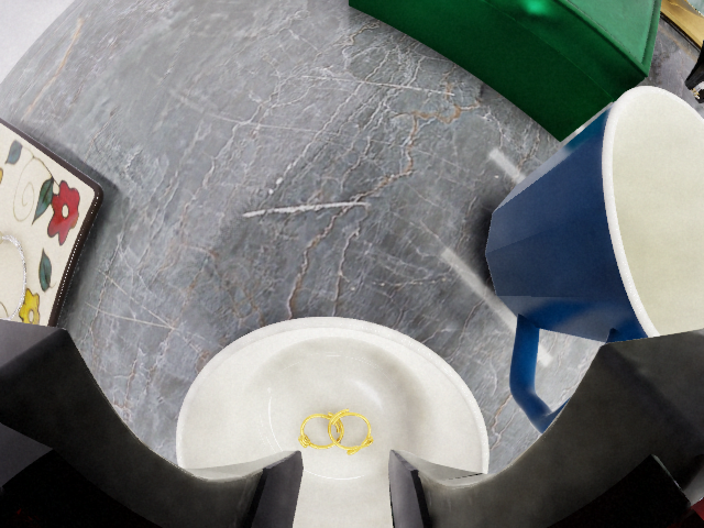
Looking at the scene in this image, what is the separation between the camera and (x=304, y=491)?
0.494 feet

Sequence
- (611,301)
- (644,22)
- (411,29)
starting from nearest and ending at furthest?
(611,301) < (644,22) < (411,29)

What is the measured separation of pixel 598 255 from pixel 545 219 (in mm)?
28

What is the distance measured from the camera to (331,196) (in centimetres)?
17.9

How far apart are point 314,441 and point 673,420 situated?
0.570ft

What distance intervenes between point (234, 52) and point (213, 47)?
0.74 inches

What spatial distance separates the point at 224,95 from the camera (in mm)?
186

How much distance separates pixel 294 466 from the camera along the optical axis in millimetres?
99

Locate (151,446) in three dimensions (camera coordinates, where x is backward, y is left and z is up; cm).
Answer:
(-16.6, 12.5, -11.3)

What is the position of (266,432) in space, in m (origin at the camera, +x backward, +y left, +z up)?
(-0.159, 0.044, -0.088)

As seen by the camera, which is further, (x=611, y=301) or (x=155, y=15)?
(x=155, y=15)

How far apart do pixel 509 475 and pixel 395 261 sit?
14.8 cm

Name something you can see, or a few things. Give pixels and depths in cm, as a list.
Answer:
- gold ring (350, 452): 15.1 cm
- silver bracelet (17, 242): 16.7 cm

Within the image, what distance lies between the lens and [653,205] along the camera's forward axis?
10.8cm

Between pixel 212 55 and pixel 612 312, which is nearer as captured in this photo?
pixel 612 312

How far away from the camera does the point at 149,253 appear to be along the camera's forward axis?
0.18 metres

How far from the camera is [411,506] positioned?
0.07 m

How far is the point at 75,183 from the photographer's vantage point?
0.527 ft
